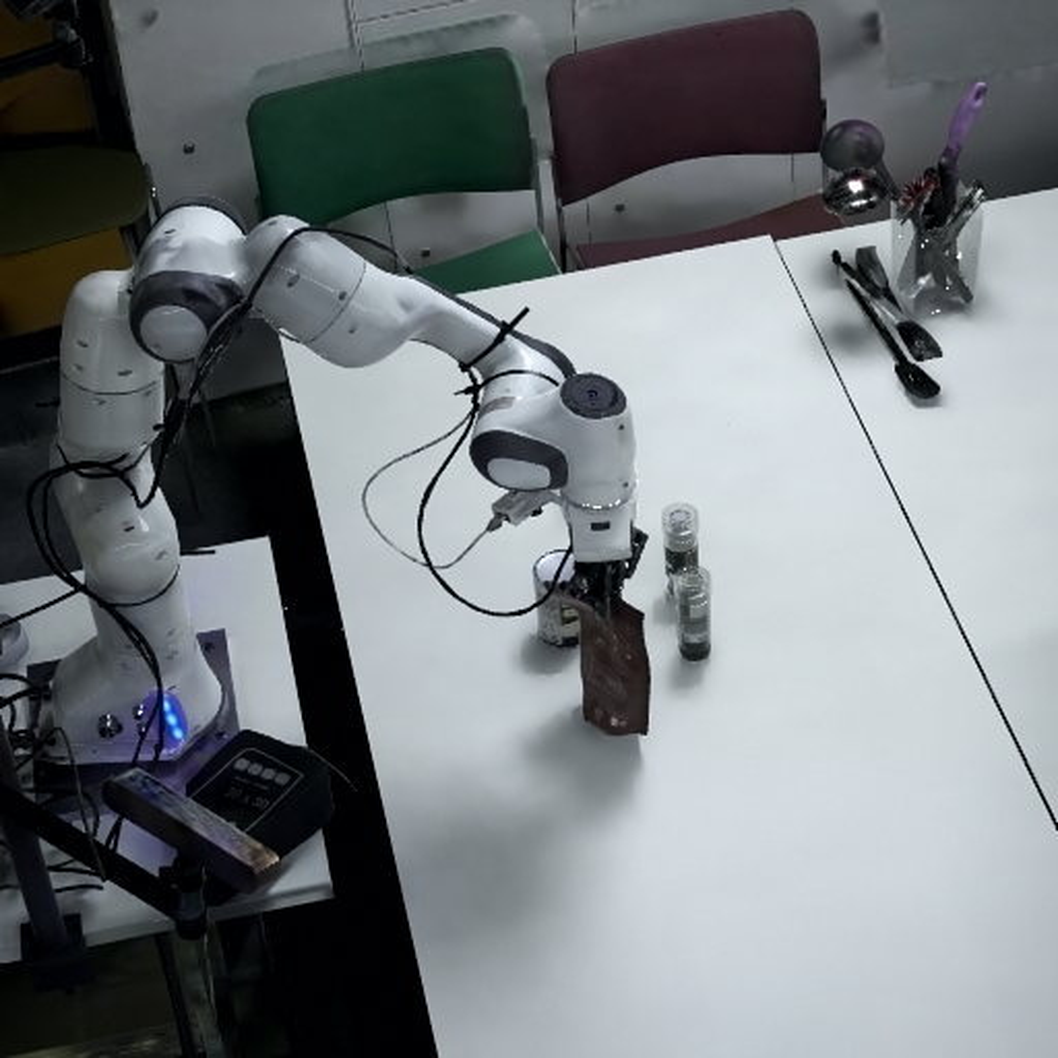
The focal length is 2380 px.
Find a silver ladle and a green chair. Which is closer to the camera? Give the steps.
Silver ladle: at (858, 187), depth: about 321.6 cm
Green chair: at (308, 143), depth: about 394.4 cm
Depths: 321.6 < 394.4
Answer: silver ladle
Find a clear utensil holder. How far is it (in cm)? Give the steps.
Location: (922, 261)
Endpoints: (890, 260), (978, 260)
Apparent size = 978 - 890 = 88 px
Actual size: about 12.9 cm
Distance = focal length * actual size / apparent size = 2380 * 12.9 / 88 = 348.9 cm
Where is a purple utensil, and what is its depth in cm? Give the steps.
Location: (968, 118)
Endpoints: (950, 163), (976, 82)
Apparent size = sqrt((976 - 950)^2 + (163 - 82)^2) = 85 px
Actual size: about 11.9 cm
Distance = focal length * actual size / apparent size = 2380 * 11.9 / 85 = 333.2 cm
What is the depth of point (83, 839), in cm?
212.8
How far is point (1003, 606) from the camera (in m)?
3.004
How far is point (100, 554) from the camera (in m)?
2.591
